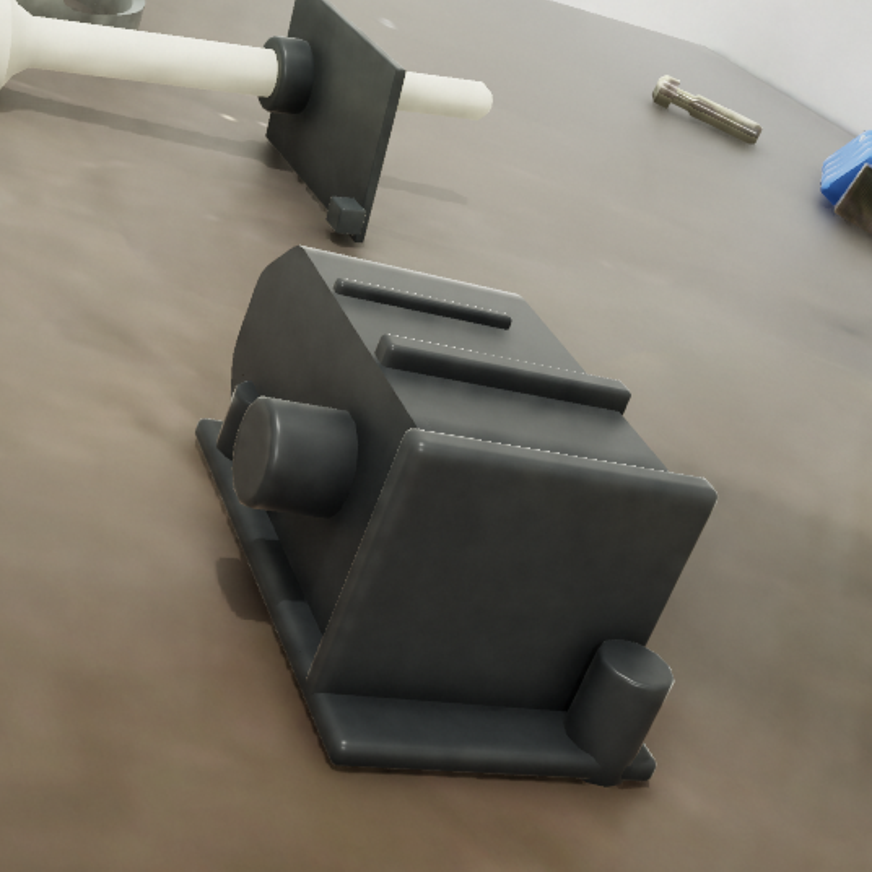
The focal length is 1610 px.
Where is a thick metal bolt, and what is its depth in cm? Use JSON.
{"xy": [695, 109], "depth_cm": 54.4}
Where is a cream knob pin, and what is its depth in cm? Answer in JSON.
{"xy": [339, 109], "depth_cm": 30.3}
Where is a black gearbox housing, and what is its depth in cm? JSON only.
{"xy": [427, 516], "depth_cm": 15.5}
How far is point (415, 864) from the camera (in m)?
0.148
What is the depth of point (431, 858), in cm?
14.9
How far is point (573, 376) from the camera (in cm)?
18.1
